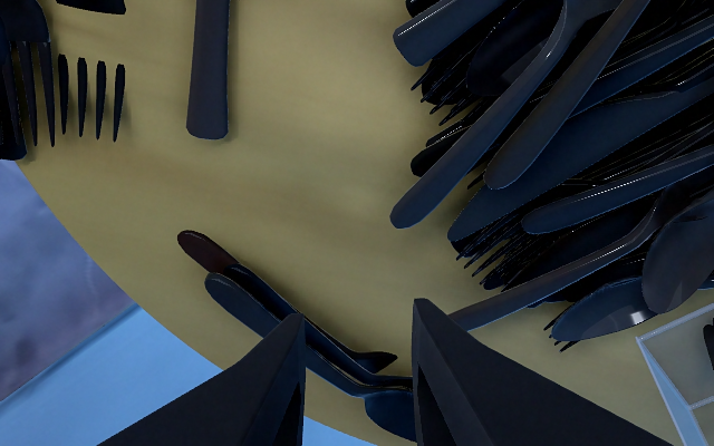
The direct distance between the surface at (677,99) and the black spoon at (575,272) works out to 6.6 cm.
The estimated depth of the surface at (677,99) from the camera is 22.5 cm.
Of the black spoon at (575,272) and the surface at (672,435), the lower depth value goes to the black spoon at (575,272).
